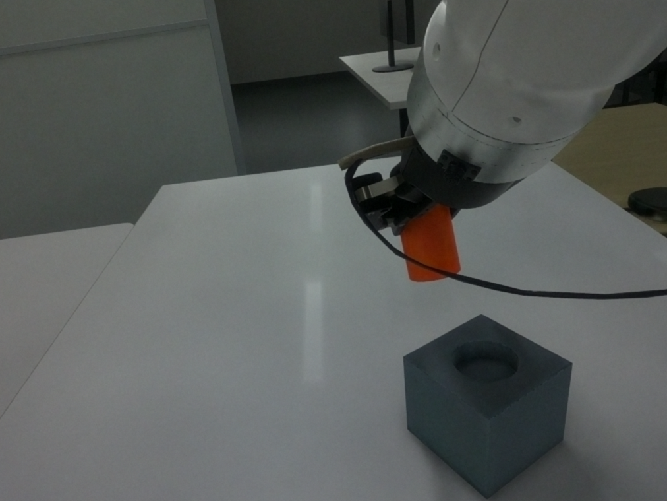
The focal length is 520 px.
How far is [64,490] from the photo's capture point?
432mm

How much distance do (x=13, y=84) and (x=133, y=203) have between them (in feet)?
1.399

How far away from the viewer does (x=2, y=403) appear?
541 mm

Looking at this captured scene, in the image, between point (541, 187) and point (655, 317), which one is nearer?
point (655, 317)

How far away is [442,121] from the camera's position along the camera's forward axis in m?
0.243

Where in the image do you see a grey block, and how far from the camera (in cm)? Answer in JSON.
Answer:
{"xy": [500, 412], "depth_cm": 35.3}

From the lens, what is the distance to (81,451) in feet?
1.537

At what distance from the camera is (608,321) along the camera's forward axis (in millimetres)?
554

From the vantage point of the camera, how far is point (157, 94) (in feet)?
4.942

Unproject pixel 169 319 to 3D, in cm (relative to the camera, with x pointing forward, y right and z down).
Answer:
(65.2, -20.5, 8.6)

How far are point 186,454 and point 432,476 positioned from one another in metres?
0.210

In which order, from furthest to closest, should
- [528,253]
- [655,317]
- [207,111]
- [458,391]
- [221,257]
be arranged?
[207,111] → [221,257] → [528,253] → [655,317] → [458,391]

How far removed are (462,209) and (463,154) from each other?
62.4cm

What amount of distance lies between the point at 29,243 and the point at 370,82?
1.645 m

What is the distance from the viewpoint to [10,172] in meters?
1.302

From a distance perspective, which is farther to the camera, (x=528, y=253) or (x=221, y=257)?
(x=221, y=257)

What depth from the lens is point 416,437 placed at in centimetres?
44.2

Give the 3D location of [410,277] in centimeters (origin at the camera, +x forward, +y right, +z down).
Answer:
(45.4, 6.7, 2.4)
